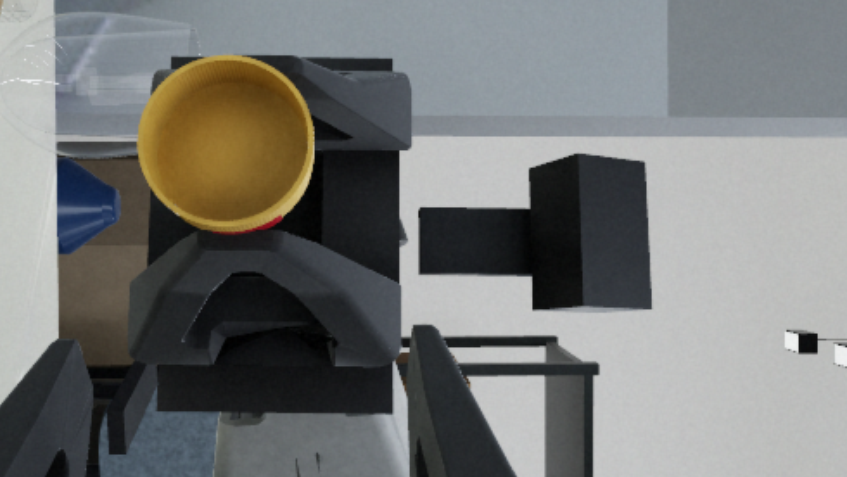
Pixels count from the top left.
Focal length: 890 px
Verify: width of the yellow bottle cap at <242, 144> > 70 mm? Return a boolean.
False
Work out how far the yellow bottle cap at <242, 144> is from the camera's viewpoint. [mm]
160 mm
